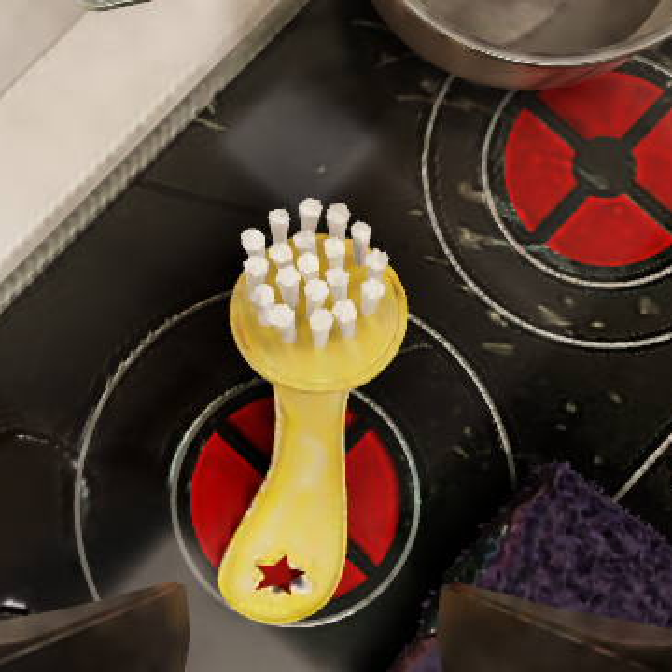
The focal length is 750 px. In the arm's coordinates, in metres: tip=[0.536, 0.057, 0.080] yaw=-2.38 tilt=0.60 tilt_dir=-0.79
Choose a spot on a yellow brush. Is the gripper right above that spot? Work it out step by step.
Yellow brush: at (314, 299)
Going straight down, the gripper lands at: (316, 543)
Error right in the image ≈ 0.000 m
Error up in the image ≈ 0.055 m
Image right, in the arm's axes = (cos(yaw), sin(yaw)) = (cos(-2.38), sin(-2.38)) = (-0.724, -0.690)
Image up, in the arm's axes = (-sin(yaw), cos(yaw)) = (0.690, -0.724)
Move = error right × image right + error up × image up = 0.000 × (-0.724, -0.690) + 0.055 × (0.690, -0.724) = (0.038, -0.040) m
Target = tip + move = (0.536, 0.057) + (0.038, -0.040) = (0.574, 0.017) m
Length of the move = √(0.038² + (-0.040)²) = 0.055 m
Lined up (within 0.02 m)? 0.055 ≥ 0.02, so no
